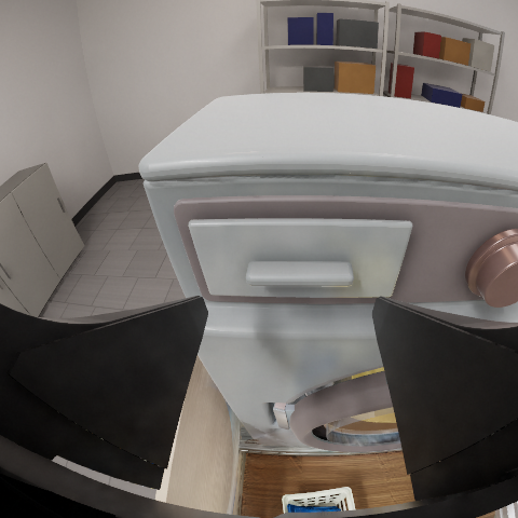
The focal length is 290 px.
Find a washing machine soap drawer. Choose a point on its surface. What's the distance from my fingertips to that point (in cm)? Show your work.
Where the fingertips would meet: pixel (288, 305), depth ≈ 12.0 cm
Washing machine soap drawer: pixel (339, 261), depth ≈ 13.5 cm
Forward = object depth − fingertip depth = 13.5 − 12.0 = 1.5 cm
Right of the fingertips ≈ 2.3 cm
Down from the fingertips ≈ -1.8 cm
Total distance = √(forward² + right² + down²) = √(1.5² + 2.3² + (-1.8)²) = 3.3 cm
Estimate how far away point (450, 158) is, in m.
0.109
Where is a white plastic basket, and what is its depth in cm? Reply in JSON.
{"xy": [351, 505], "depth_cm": 30.5}
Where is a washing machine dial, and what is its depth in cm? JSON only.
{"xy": [504, 262], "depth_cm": 11.9}
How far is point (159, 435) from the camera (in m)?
0.071
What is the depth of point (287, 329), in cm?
16.4
